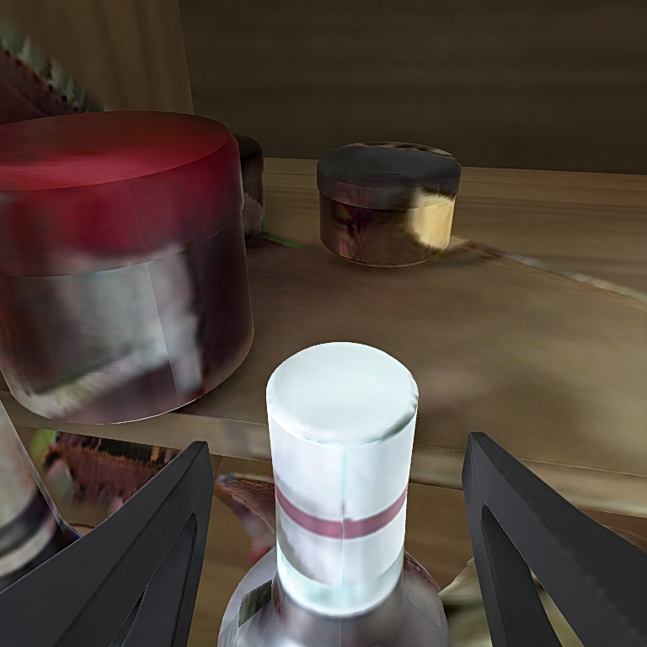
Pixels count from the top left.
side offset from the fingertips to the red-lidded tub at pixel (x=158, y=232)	3.9 cm left
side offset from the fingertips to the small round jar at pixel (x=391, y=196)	2.1 cm right
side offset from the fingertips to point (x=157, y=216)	3.9 cm left
